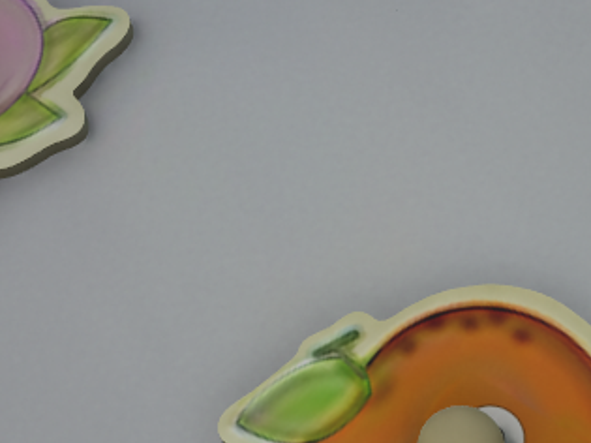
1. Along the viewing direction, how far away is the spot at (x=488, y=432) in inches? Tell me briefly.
Looks like 8.1 inches.
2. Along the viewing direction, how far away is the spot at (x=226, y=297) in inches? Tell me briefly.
Looks like 9.3 inches.
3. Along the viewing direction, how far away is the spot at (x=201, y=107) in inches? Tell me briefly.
Looks like 9.9 inches.
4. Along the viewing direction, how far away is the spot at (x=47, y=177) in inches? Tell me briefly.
Looks like 9.8 inches.
